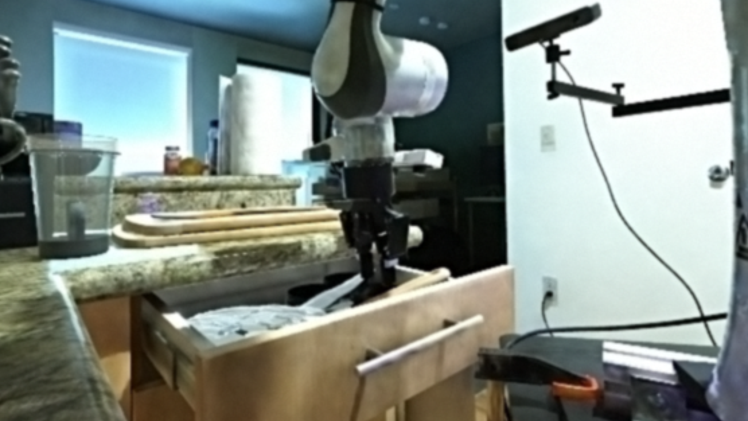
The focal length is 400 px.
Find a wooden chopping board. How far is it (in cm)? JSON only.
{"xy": [120, 236], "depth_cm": 60.9}
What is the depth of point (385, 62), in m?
0.42
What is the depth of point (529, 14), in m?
1.87
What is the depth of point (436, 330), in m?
0.50
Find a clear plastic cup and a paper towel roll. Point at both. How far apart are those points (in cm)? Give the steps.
Clear plastic cup: at (84, 163), depth ≈ 50.9 cm
Paper towel roll: at (254, 135), depth ≈ 106.8 cm
Offset across the image ≈ 9.7 cm
Depth offset = 106.8 - 50.9 = 55.9 cm
Distance = sqrt(offset across the image^2 + depth offset^2) = sqrt(9.7^2 + 55.9^2) = 56.7 cm
